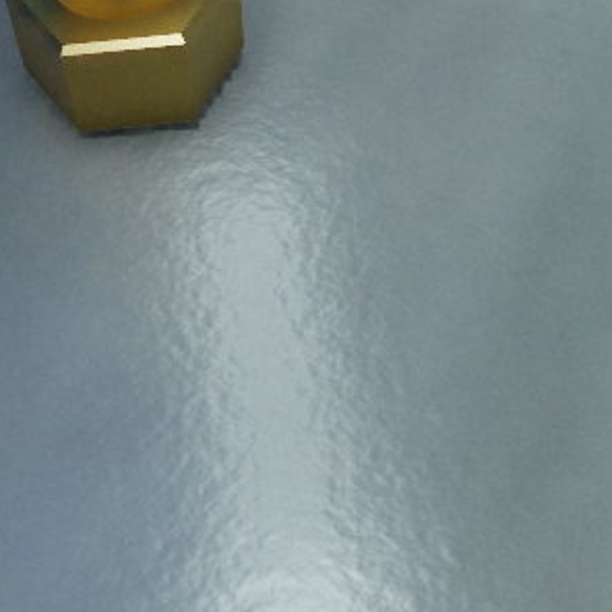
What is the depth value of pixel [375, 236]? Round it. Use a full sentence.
Pixel [375, 236] appears at a camera distance of 15 cm.

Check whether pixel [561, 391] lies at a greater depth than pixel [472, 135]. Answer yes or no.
No

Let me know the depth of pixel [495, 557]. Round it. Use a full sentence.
Looking through the camera, pixel [495, 557] is about 12 cm away.

